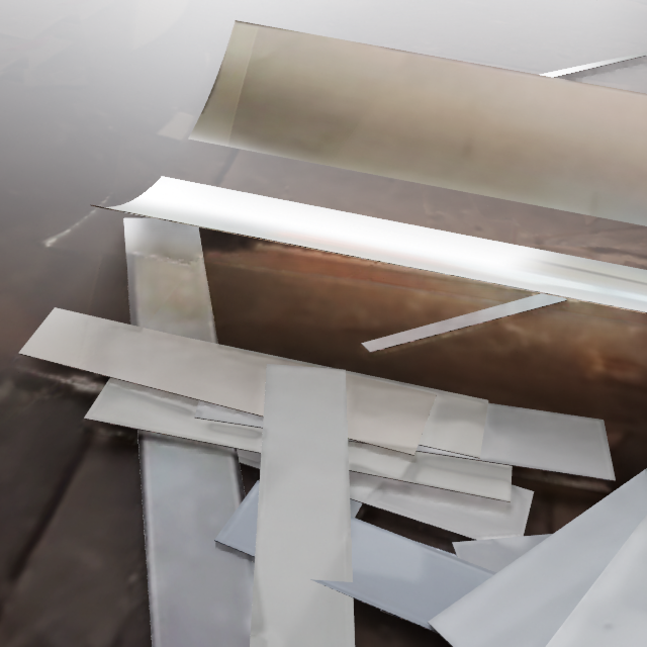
### distance from camera to the spot at pixel (103, 462)? Tell me briefly.
It's roughly 0.267m from the lens.

### How far into the scene is the off-white strip at (173, 422), counting from the camera? Tell me briefly.
0.276m, roughly.

### Depth of the pale blue-grey strip at (433, 576) from the viewer? Tell me briefly.
It's roughly 0.242m from the lens.

### Which is closer: the curled sheet at (579, 141), the spot at pixel (381, 510)? Tell me briefly.
the spot at pixel (381, 510)

### What's the distance to the spot at pixel (328, 218) from the camera position? Tell me briefly.
Roughly 0.376m from the viewpoint.

